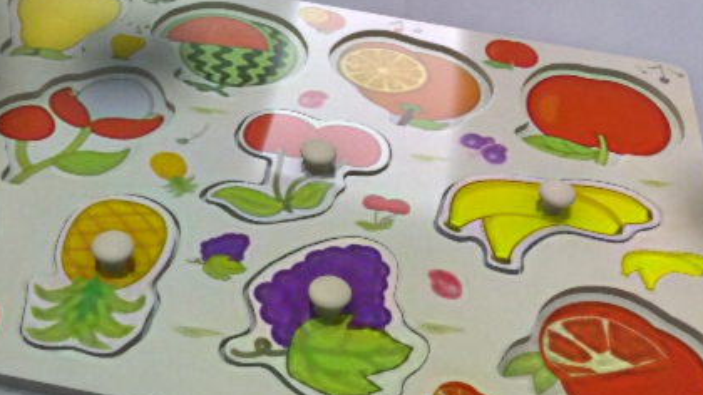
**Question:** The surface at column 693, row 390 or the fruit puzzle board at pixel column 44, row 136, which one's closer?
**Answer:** surface at column 693, row 390

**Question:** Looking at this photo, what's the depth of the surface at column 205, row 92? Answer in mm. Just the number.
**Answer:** 380

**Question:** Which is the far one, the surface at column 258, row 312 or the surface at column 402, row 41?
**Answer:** surface at column 402, row 41

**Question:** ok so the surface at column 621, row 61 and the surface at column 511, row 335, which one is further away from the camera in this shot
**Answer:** surface at column 621, row 61

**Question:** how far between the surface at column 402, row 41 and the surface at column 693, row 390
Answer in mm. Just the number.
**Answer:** 194

